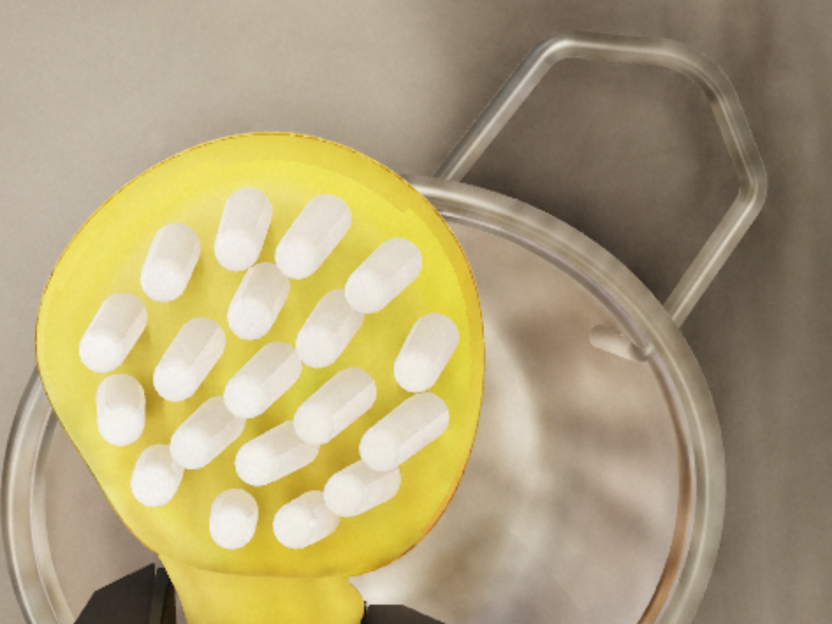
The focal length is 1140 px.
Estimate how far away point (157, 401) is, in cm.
10.4
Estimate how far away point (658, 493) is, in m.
0.162
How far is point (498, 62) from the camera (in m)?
0.165
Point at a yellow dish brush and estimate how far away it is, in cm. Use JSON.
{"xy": [182, 368], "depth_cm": 9.2}
